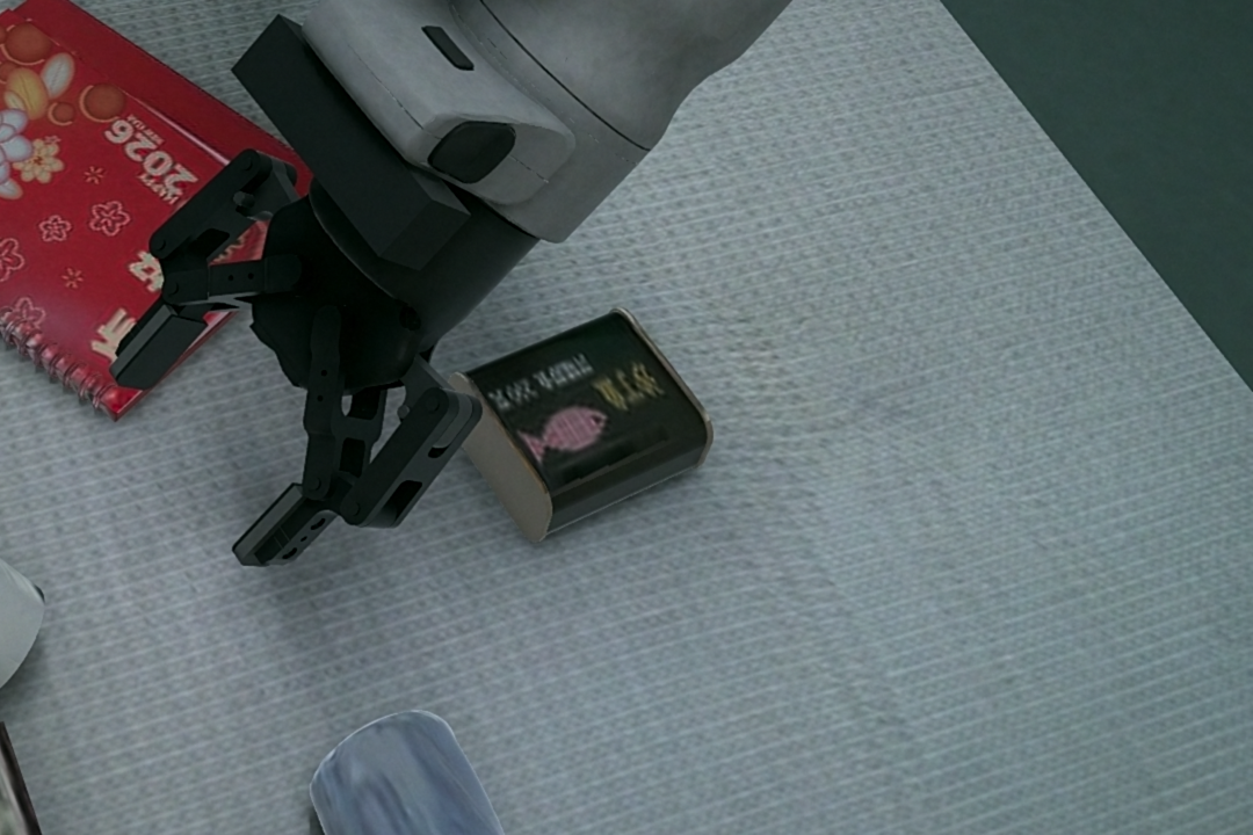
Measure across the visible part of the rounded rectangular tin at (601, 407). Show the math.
Real span ≈ 10.2 cm
Edge pixels: (475, 466), (677, 373)
Apparent span = √((677 − 475)² + (466 − 373)²) = 222 px
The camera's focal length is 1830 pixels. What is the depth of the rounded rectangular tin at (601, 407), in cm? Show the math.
Depth = focal length × real span ÷ apparent span = 1830 × 10.2 ÷ 222 = 84.1 cm
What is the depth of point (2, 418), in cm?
81.5
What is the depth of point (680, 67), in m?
0.605
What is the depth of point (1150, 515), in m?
0.888
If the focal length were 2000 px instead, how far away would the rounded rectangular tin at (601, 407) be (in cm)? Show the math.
Depth = focal length × real span ÷ apparent span = 2000 × 10.2 ÷ 222 = 91.9 cm
